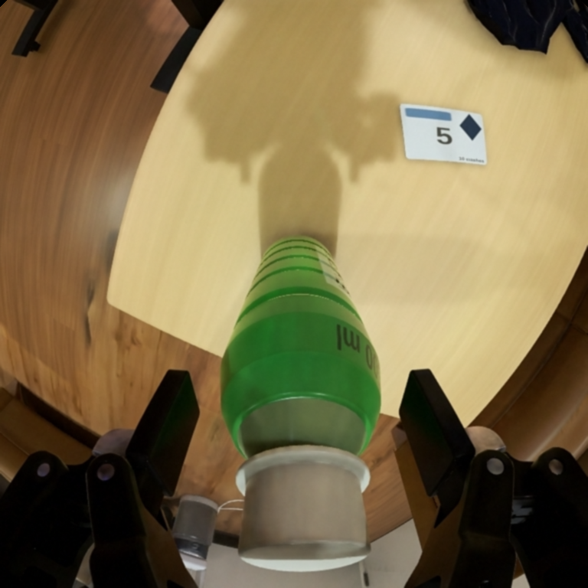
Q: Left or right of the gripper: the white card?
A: right
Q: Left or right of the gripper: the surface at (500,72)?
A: right
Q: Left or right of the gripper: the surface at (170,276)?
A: left
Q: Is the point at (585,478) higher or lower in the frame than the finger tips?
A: lower
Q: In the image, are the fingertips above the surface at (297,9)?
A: no
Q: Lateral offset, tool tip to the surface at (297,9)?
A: 1 millimeter to the right
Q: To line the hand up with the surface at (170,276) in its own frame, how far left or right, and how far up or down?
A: left: 11.5 cm / down: 1.3 cm
